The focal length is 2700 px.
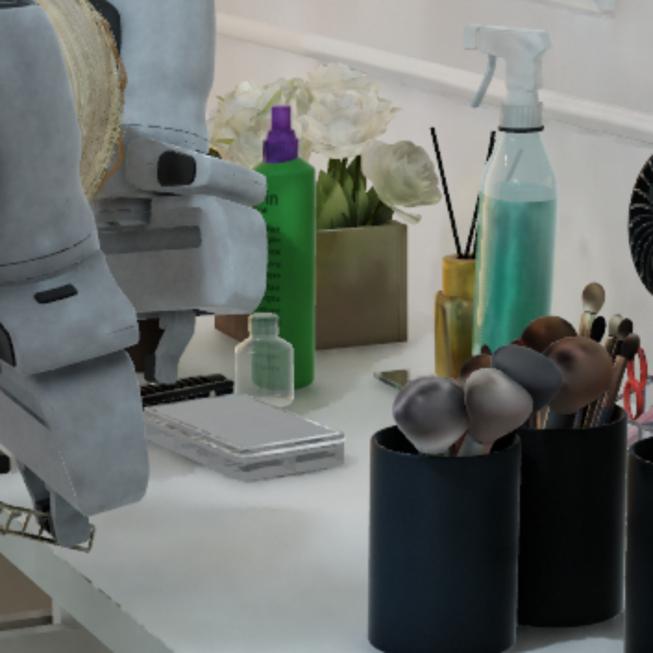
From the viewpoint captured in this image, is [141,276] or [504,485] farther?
[141,276]

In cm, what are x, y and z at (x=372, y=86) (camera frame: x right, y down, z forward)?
(3.5, -18.3, 206.1)

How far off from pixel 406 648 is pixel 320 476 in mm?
352

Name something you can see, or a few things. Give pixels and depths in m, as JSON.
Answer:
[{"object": "teal trigger spray bottle", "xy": [522, 208], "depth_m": 1.745}, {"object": "clear plastic cases", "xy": [241, 452], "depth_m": 1.655}]

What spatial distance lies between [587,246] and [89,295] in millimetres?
892

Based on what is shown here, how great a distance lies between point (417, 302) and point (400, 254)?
0.448m

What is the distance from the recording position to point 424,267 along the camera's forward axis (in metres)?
2.458

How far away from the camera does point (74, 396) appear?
1320mm

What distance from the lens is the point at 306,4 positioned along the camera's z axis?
266.1cm

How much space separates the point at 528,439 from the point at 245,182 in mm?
469

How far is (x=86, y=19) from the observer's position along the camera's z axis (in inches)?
64.37

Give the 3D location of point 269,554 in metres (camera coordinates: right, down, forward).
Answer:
(-0.032, 0.128, 1.513)

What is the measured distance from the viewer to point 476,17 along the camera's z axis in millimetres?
2315

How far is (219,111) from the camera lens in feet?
6.719

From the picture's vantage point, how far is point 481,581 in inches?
52.10

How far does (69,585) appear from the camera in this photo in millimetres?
1500
